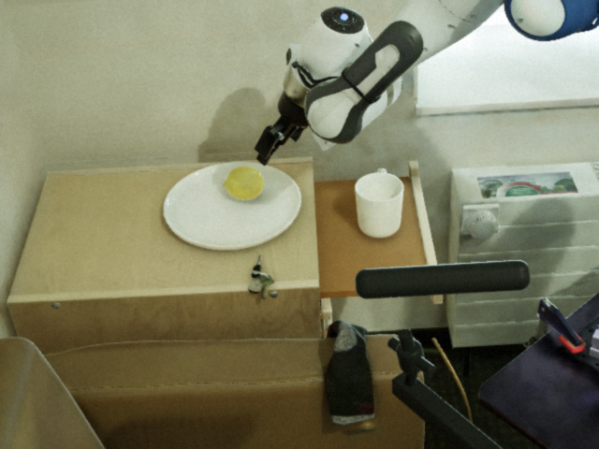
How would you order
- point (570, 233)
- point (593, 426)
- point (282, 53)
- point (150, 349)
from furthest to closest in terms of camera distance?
1. point (570, 233)
2. point (282, 53)
3. point (150, 349)
4. point (593, 426)

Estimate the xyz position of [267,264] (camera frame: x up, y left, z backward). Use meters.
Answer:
(-0.072, 0.058, -1.715)

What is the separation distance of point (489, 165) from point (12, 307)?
3.476 feet

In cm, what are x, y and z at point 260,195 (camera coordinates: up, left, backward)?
(5.6, 7.6, -186.3)

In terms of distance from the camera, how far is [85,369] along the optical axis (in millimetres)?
1582

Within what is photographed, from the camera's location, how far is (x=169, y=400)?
61.53 inches

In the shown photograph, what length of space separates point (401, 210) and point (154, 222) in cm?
48.2

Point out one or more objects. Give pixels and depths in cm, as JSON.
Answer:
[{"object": "dark sock", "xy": [343, 375], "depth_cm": 152.8}, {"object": "white cup", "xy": [387, 197], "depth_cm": 183.8}, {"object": "yellow lemon", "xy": [244, 181], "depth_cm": 181.2}, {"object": "keys", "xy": [255, 283], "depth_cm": 166.6}]

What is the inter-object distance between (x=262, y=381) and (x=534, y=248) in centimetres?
82.7

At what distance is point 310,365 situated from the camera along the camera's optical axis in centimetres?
156.6

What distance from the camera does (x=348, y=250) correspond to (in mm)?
1794

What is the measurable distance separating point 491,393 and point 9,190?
38.13 inches

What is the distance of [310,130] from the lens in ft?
6.703

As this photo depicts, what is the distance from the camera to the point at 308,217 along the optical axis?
1813 millimetres

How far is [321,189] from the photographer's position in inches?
76.64

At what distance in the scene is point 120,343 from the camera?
5.297 feet

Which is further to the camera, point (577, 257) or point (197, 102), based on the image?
point (577, 257)

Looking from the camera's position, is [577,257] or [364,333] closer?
[364,333]
